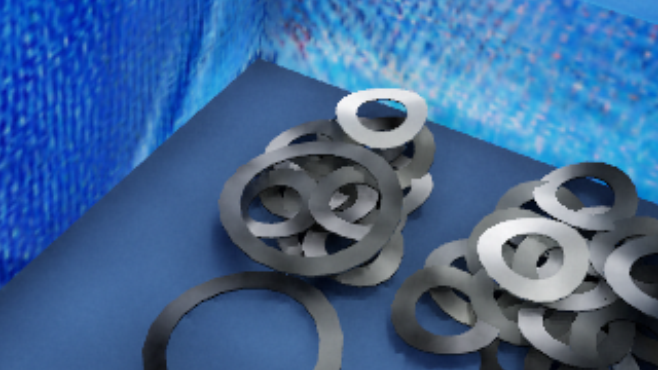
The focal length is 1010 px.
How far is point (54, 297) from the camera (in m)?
0.141
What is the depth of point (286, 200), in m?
0.148
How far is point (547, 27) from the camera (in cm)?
14.6
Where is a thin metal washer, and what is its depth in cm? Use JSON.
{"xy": [496, 266], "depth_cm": 12.9}
